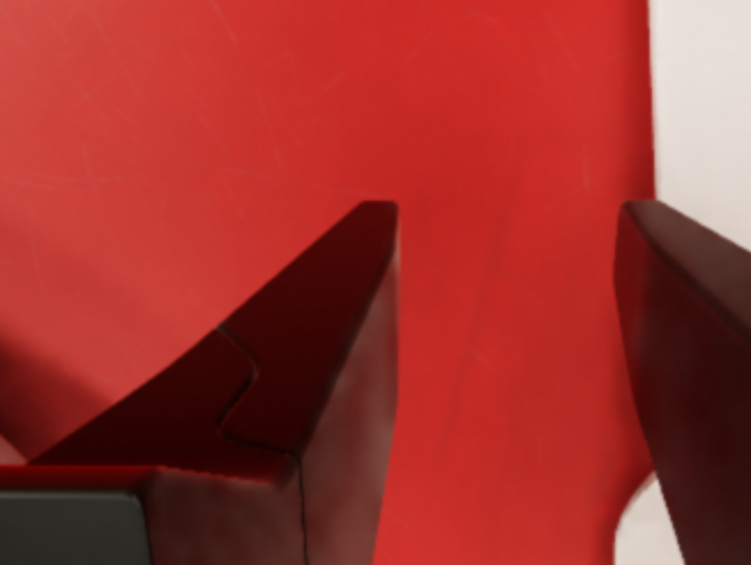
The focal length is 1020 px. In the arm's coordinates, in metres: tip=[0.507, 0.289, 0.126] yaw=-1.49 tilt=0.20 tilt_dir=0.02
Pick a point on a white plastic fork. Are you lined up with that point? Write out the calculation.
White plastic fork: at (701, 33)
Where the gripper would land: (473, 134)
Error right in the picture ~ 0.033 m
Error up in the picture ~ 0.016 m
Picture right, in the arm's axes = (cos(yaw), sin(yaw)) = (cos(-1.49), sin(-1.49)) = (0.081, -0.997)
Picture up, in the arm's axes = (-sin(yaw), cos(yaw)) = (0.997, 0.081)
Move = error right * picture right + error up * picture up = 0.033 * (0.081, -0.997) + 0.016 * (0.997, 0.081) = (0.019, -0.032) m
Target = tip + move = (0.507, 0.289) + (0.019, -0.032) = (0.526, 0.257) m
Distance to move = sqrt(0.019**2 + (-0.032)**2) = 0.037 m
Lined up (within 0.02 m)? 0.037 >= 0.02, so no
